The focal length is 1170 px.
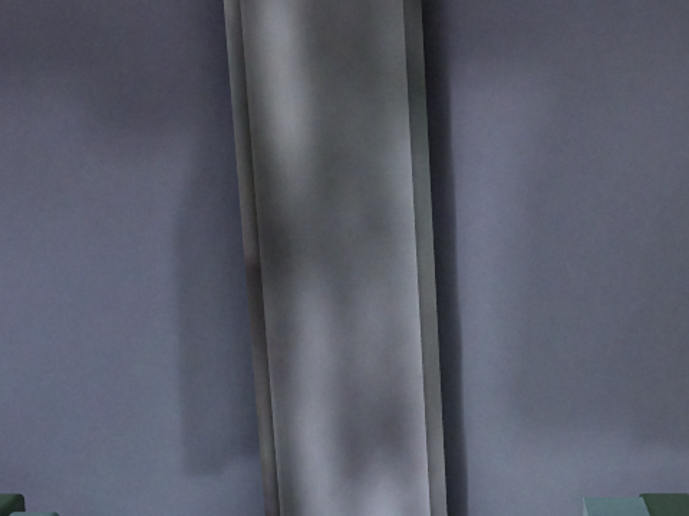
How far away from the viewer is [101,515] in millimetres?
115

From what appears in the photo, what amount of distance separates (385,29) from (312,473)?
1.54 inches

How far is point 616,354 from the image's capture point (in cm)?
11.1

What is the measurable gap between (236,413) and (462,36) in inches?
1.63

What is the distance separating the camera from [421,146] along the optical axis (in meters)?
0.100

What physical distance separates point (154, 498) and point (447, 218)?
3.9 centimetres

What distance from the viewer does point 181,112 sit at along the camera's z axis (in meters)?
0.110

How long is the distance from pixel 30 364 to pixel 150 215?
0.018 meters

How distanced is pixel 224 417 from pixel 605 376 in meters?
0.037

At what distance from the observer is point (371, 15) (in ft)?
0.321

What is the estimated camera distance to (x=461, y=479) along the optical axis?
0.371 ft

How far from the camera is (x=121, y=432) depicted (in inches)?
4.49

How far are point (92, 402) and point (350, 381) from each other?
0.027 m

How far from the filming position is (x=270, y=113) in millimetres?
99

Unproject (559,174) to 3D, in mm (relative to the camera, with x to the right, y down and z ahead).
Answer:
(20, -8, 109)

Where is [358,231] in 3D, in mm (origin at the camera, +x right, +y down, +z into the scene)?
(1, -2, 101)

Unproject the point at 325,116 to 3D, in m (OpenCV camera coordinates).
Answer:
(-0.002, -0.012, 0.099)

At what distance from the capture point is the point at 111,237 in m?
0.111
